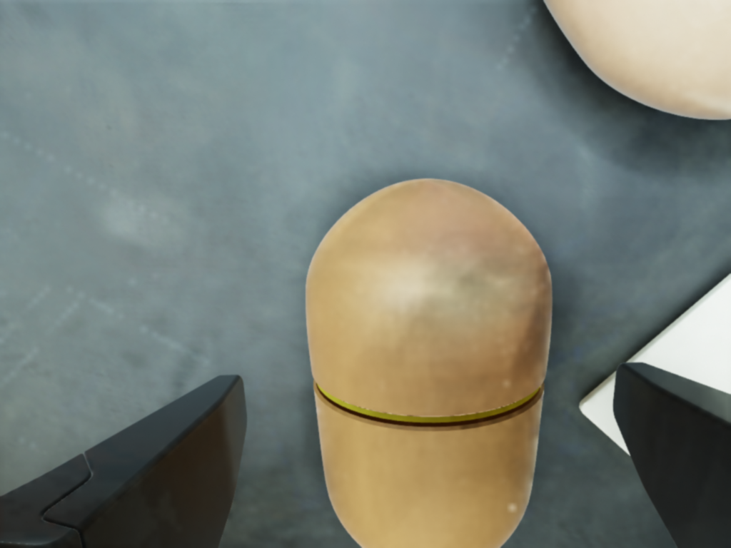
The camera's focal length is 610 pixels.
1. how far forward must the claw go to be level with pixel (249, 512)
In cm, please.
3 cm
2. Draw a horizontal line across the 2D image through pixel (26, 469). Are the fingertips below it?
no
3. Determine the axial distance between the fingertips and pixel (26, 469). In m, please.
0.03 m
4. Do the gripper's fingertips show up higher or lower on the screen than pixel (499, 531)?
higher
